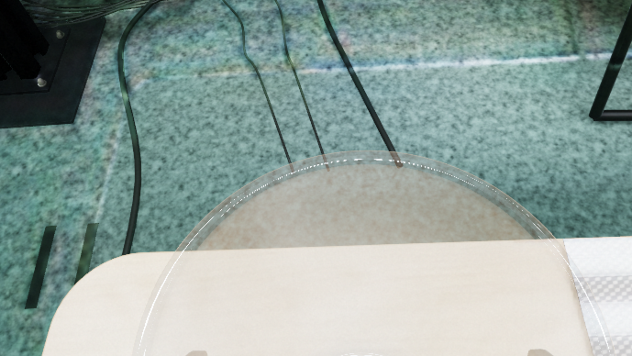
camera-to-pixel x=460, y=28 distance: 1.2 metres.
nearest to cam (pixel x=275, y=78|pixel x=606, y=143): Pixel x=606, y=143.
pixel x=202, y=67 camera depth: 1.3 metres.
est. distance pixel x=294, y=26 to pixel x=606, y=143: 0.7 metres.
camera depth of pixel x=463, y=70: 1.2 metres.
